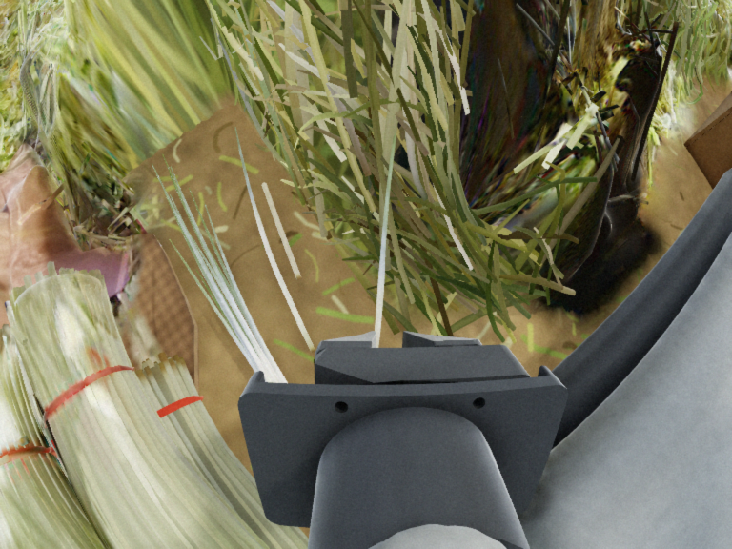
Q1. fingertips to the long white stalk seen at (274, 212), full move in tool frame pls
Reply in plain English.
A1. It's 9.7 centimetres to the left, 6.1 centimetres up and 13.9 centimetres forward.

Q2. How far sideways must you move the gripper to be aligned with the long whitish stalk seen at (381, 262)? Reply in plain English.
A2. 0.3 centimetres to the left or so.

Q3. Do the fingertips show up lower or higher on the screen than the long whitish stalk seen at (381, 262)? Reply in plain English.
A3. The fingertips are lower in the image.

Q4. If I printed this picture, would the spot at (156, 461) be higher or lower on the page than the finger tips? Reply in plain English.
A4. The spot at (156, 461) is lower in the picture.

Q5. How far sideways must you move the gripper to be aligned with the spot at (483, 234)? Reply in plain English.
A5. 7.3 centimetres to the right or so.

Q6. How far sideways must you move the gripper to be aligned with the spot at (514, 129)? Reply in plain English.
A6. 8.4 centimetres to the right or so.

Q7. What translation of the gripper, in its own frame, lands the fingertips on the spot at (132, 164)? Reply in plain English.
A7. In the end effector's frame, the offset from the fingertips to the spot at (132, 164) is 27.3 centimetres to the left, 12.0 centimetres up and 16.9 centimetres forward.

